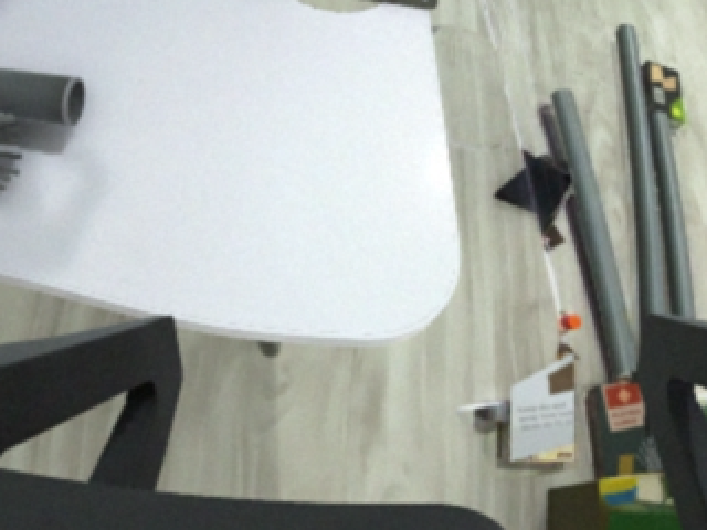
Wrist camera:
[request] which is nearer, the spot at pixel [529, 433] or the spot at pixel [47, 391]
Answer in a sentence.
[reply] It's the spot at pixel [47, 391].
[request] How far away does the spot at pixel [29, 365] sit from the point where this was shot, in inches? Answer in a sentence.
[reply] The depth is 2.7 inches.
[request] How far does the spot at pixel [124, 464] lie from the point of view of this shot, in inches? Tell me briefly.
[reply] Close to 3.9 inches.
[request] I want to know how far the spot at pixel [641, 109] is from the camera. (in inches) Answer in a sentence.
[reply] Its depth is about 28.3 inches.
